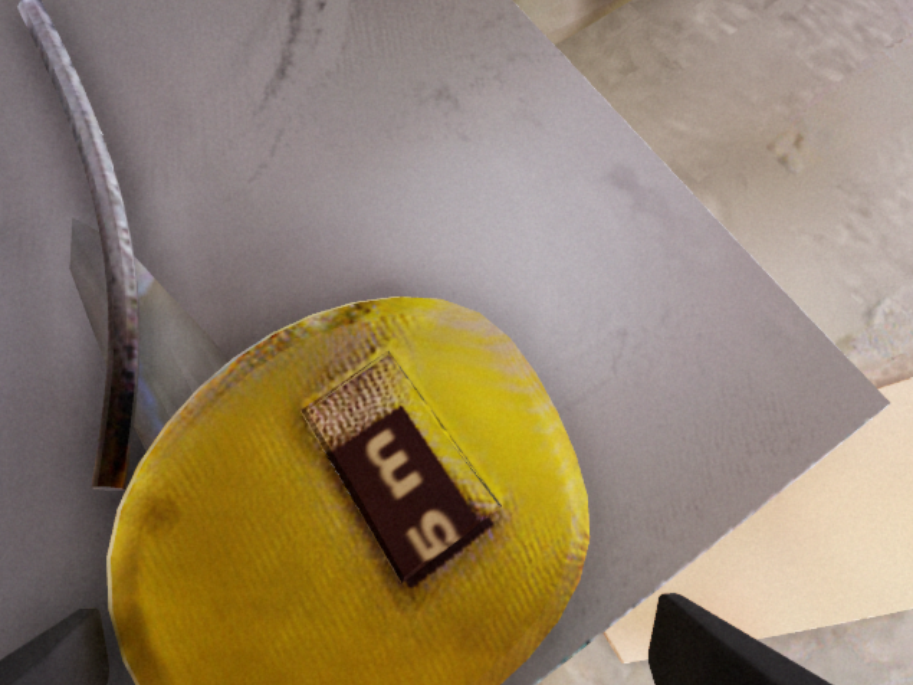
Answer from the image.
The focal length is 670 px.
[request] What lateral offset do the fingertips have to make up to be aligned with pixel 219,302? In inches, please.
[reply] 1.4 to the left
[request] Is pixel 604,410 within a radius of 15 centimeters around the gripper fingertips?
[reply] Yes
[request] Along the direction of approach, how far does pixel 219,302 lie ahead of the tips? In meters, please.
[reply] 0.061
